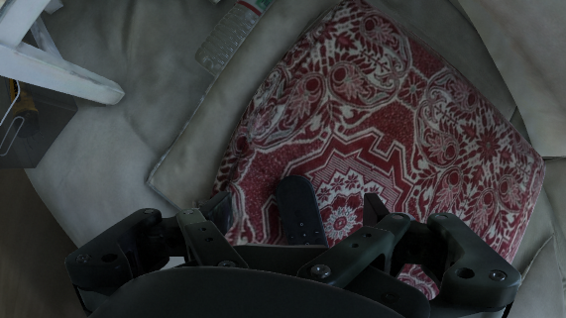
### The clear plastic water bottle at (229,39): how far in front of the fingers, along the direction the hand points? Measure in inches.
Approximately 6.6 in

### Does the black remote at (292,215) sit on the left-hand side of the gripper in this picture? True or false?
True

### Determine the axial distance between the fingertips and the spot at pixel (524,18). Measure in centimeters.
Approximately 6.7 cm

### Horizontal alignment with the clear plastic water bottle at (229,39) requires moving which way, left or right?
Left

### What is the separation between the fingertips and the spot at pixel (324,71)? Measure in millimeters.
Approximately 161 mm

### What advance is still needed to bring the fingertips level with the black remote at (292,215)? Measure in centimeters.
Approximately 7.7 cm

